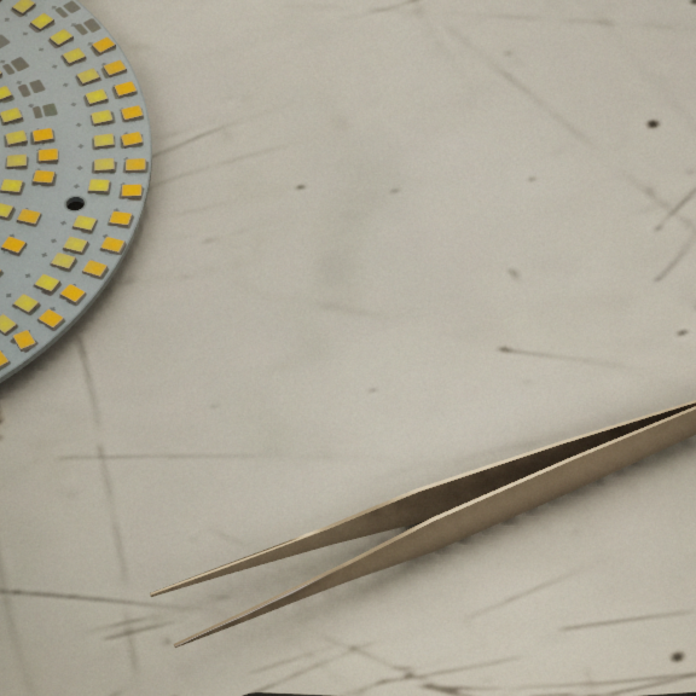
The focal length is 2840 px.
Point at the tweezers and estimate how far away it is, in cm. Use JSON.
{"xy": [463, 504], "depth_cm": 45.1}
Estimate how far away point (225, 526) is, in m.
0.46
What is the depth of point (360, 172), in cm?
50.8
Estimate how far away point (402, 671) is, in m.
0.44
